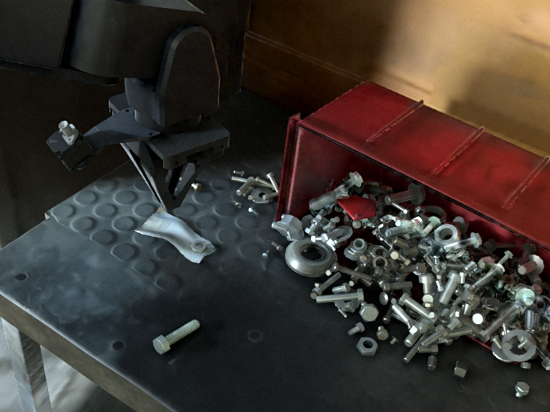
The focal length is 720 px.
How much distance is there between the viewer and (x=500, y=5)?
0.690m

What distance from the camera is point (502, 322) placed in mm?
638

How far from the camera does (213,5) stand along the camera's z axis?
2.974 feet

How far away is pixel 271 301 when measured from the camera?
65.4 cm

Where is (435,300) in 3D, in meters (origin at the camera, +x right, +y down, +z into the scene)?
(0.146, 0.085, 0.646)

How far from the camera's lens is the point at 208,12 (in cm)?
90.4

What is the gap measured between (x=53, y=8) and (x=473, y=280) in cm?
42.8

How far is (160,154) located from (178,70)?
0.073 m

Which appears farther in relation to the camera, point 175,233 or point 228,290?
point 175,233

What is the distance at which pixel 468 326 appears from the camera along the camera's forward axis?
0.631 meters

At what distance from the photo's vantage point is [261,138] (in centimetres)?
84.9

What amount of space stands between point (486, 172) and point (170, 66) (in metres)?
0.283

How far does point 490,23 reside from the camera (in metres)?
0.705

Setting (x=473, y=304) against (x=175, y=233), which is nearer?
(x=473, y=304)

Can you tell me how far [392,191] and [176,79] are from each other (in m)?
0.285

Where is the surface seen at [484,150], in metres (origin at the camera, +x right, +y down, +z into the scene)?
(0.190, -0.050, 0.645)

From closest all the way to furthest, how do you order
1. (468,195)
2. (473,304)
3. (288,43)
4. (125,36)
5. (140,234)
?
(125,36) < (468,195) < (473,304) < (140,234) < (288,43)
